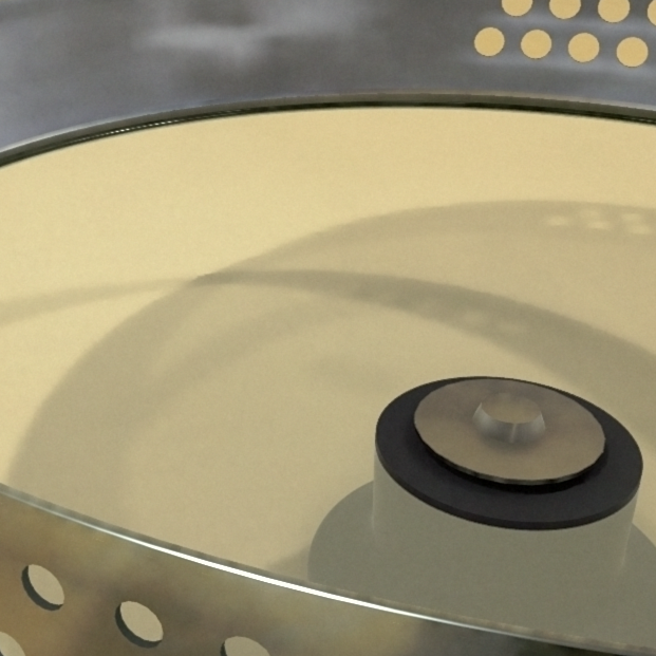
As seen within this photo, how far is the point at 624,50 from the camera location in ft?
1.261

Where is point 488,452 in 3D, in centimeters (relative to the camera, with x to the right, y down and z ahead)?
(2.1, 1.7, 15.4)

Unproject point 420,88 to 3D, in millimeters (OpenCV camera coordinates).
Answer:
(20, -51, 238)

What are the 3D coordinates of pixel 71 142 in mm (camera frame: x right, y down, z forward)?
(-50, -36, 214)

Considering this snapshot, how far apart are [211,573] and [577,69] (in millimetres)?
198

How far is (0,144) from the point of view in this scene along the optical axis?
19.4 centimetres

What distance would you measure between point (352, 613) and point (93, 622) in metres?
0.015

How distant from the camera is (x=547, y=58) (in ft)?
0.766

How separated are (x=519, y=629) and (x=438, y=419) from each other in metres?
0.109

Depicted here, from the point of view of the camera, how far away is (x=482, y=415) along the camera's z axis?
0.520 feet

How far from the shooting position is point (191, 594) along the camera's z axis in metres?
0.056

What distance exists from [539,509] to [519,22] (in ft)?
0.393

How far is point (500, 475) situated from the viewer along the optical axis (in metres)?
0.150

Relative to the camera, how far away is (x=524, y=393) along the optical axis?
0.169 metres

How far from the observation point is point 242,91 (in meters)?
0.228

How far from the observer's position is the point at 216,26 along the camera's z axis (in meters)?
0.219
